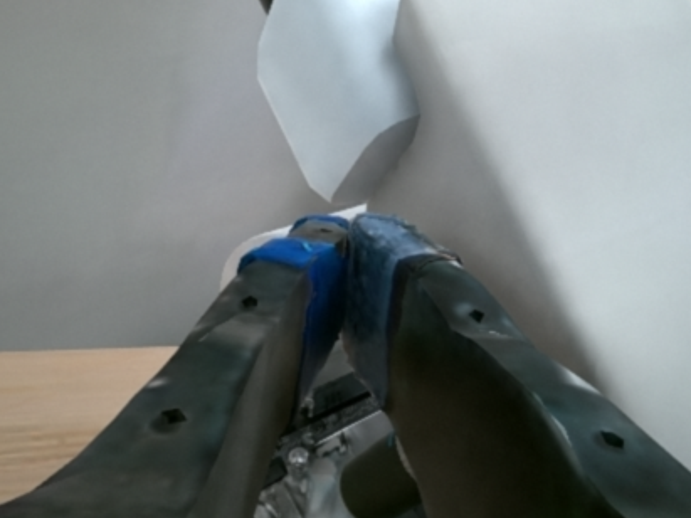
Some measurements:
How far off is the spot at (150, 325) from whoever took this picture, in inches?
52.5 in.
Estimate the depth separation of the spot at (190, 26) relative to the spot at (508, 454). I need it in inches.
38.7 in.
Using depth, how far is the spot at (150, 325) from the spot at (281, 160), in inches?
17.4 in.
